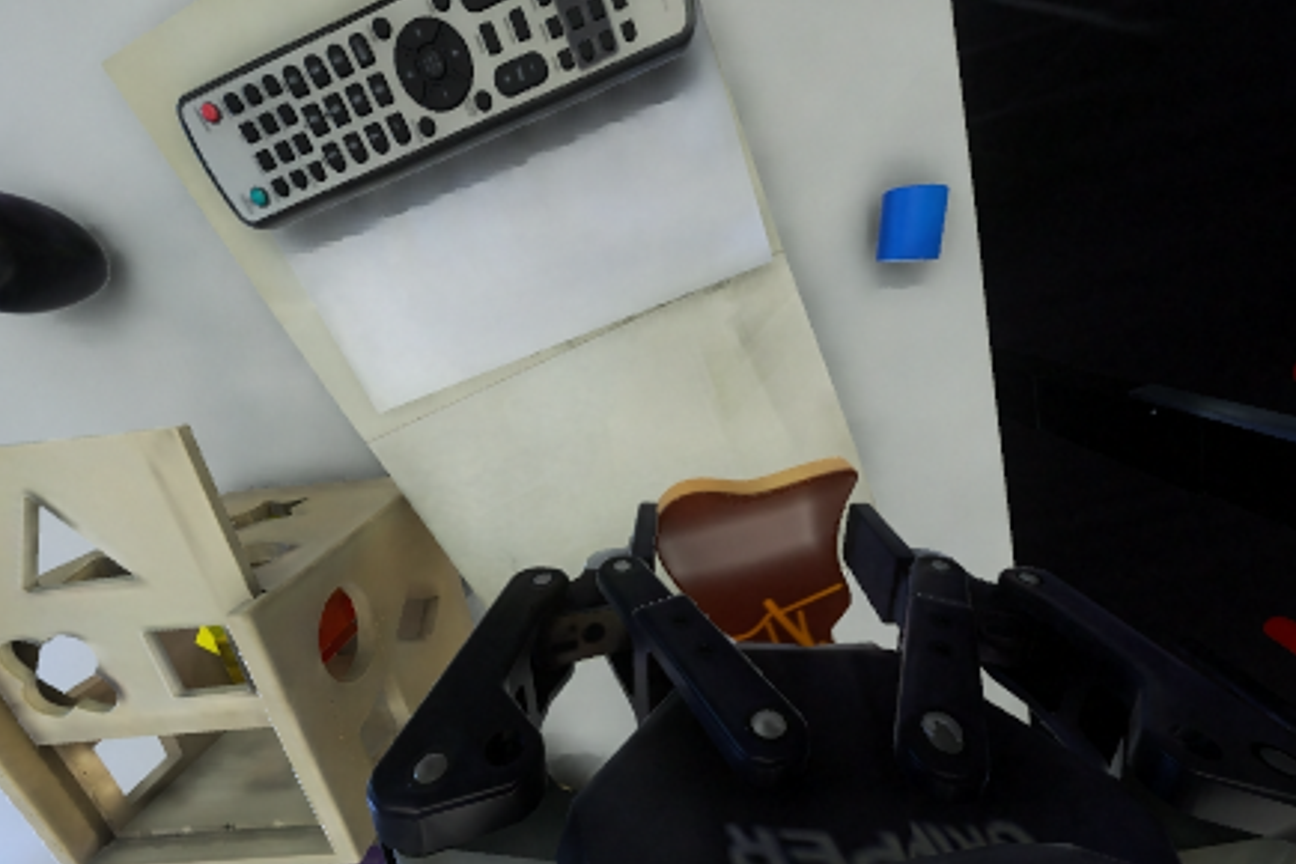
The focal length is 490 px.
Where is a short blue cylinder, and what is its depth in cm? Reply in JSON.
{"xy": [913, 239], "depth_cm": 23.9}
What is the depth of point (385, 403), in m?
0.253
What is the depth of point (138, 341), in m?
0.283
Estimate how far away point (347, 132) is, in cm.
19.4
